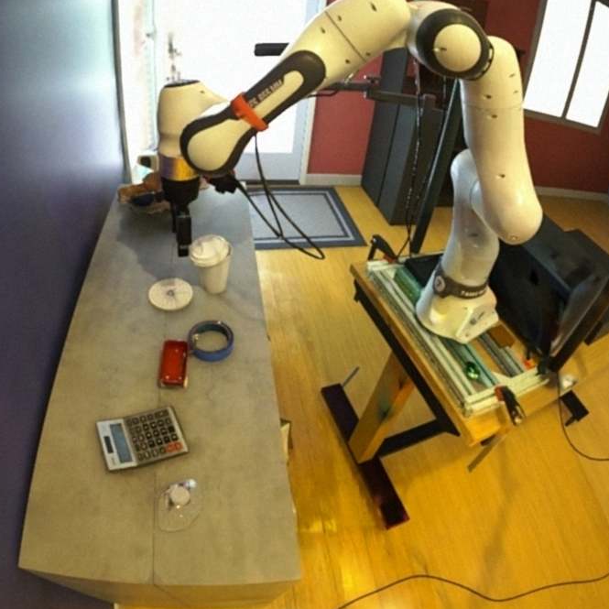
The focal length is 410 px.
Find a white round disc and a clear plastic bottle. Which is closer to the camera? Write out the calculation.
White round disc: at (168, 297), depth: about 93.8 cm
Clear plastic bottle: at (174, 516), depth: about 54.1 cm
Comparison: 54.1 < 93.8
Closer: clear plastic bottle
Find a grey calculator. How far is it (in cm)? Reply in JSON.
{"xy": [121, 435], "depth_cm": 64.4}
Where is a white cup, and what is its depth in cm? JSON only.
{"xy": [214, 278], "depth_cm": 93.1}
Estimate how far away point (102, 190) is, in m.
1.288
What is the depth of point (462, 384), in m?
0.777
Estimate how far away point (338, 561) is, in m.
1.080
